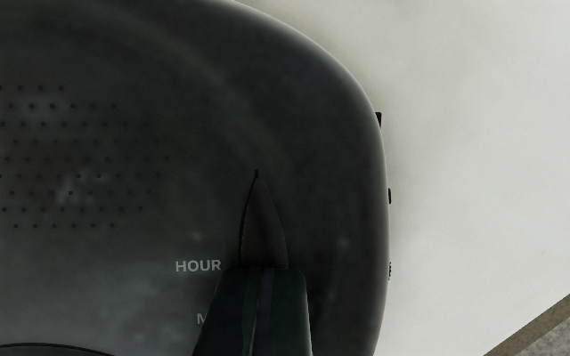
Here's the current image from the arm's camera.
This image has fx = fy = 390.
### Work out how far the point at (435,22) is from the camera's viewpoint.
0.107 m

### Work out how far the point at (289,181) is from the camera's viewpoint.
0.071 m

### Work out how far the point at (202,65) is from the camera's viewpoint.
0.065 m

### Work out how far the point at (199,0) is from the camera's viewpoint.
0.067 m

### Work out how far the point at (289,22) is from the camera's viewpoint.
0.107 m

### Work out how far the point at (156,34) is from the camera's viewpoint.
0.065 m

